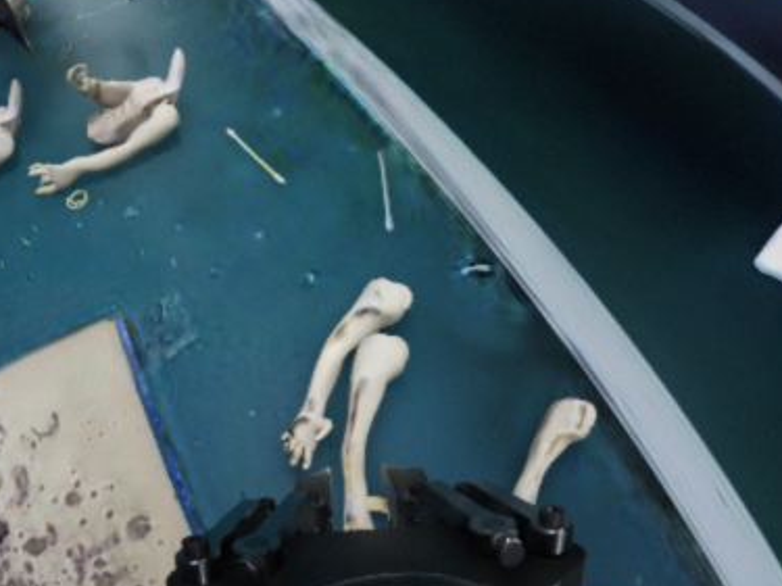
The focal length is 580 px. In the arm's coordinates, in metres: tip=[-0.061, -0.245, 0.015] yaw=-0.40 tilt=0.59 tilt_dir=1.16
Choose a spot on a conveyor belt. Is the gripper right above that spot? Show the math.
Conveyor belt: pixel (545, 151)
Where the gripper would land: (355, 480)
Error right in the picture ≈ 0.153 m
Error up in the picture ≈ 0.224 m
Picture right, in the arm's axes = (cos(yaw), sin(yaw)) = (cos(-0.40), sin(-0.40)) = (0.921, -0.389)
Picture up, in the arm's axes = (-sin(yaw), cos(yaw)) = (0.389, 0.921)
Move = error right × picture right + error up × picture up = 0.153 × (0.921, -0.389) + 0.224 × (0.389, 0.921) = (0.228, 0.147) m
Target = tip + move = (-0.061, -0.245) + (0.228, 0.147) = (0.167, -0.098) m
Distance to move = √(0.228² + 0.147²) = 0.271 m
Lined up (within 0.02 m)? 0.271 ≥ 0.02, so no
